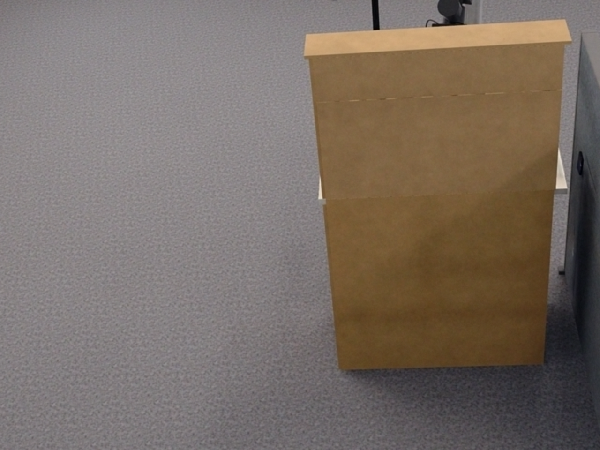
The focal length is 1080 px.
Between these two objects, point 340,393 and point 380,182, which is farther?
point 340,393

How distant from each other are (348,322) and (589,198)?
0.768 meters

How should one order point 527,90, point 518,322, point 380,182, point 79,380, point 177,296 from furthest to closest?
point 177,296
point 79,380
point 518,322
point 380,182
point 527,90

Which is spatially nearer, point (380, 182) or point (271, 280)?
point (380, 182)

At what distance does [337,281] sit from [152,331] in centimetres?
74.9

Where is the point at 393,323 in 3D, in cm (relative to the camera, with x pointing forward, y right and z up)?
(313.5, 27.1, -28.8)

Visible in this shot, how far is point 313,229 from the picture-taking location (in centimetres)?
383.2

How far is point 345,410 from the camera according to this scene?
3129 millimetres

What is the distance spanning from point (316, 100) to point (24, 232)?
1.698 metres

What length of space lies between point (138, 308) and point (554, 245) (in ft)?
4.640

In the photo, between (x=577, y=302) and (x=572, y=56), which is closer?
(x=577, y=302)

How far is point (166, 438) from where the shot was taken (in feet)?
10.191

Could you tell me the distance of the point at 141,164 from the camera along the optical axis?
4274 millimetres

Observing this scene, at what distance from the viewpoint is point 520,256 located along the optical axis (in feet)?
9.705

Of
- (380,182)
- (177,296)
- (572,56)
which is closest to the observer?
(380,182)

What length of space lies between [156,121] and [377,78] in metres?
2.041

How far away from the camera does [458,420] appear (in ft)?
10.032

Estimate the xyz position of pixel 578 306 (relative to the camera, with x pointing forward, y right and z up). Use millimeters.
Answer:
(3262, 844, -247)

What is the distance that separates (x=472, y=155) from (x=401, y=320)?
0.598m

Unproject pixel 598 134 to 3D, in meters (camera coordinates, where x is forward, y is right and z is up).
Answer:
(2.809, 0.779, 0.237)

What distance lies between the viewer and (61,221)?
401.6 cm

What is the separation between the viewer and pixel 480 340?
315.6 cm

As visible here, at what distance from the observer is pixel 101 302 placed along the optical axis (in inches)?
142.52
